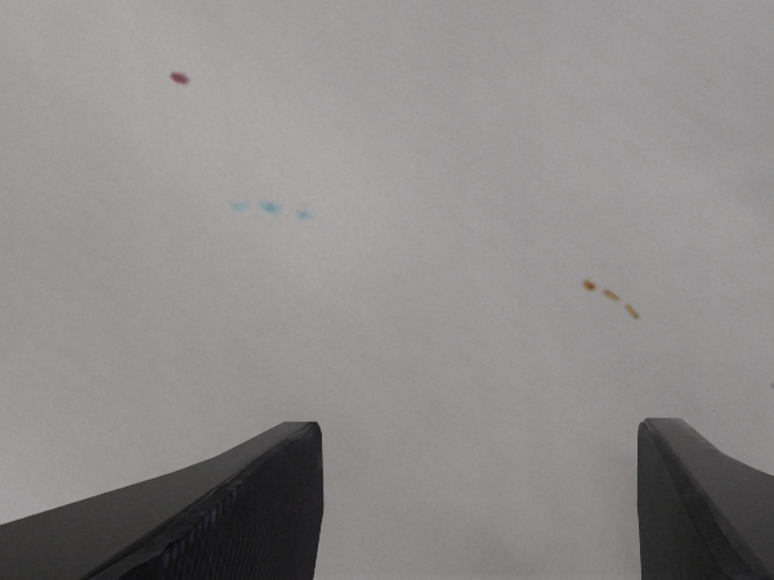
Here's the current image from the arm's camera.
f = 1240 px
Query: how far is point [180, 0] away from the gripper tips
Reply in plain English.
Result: 13.8 centimetres, roughly.
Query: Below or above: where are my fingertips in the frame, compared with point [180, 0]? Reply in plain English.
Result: The fingertips appear below point [180, 0] in the frame.
